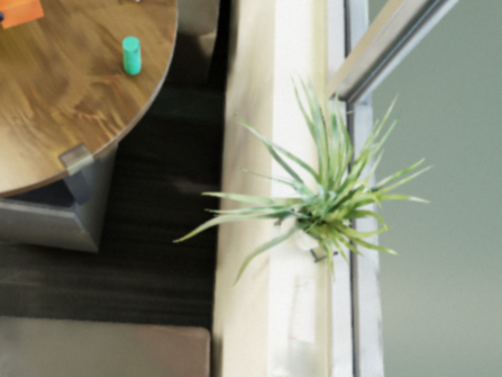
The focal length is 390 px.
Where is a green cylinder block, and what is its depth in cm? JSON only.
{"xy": [133, 66], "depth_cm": 67.9}
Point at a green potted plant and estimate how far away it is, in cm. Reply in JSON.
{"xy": [315, 229], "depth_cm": 75.6}
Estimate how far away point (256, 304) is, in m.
0.953
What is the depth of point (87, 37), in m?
0.702
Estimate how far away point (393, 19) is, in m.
0.705
